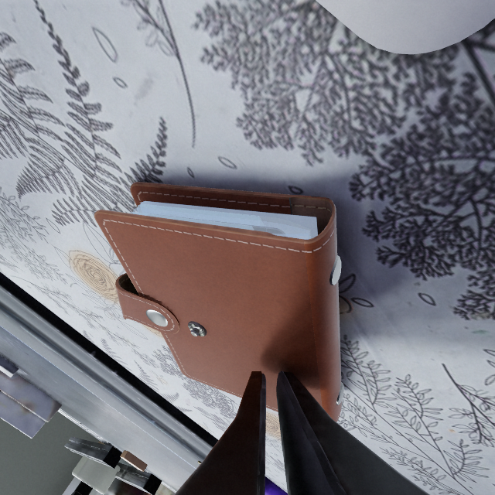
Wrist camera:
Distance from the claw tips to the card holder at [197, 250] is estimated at 5.1 centimetres.
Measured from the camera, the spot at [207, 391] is 23.3 centimetres away.
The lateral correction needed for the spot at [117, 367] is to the left.
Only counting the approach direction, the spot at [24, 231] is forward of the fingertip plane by 8.8 centimetres.
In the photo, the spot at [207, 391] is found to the left of the gripper.
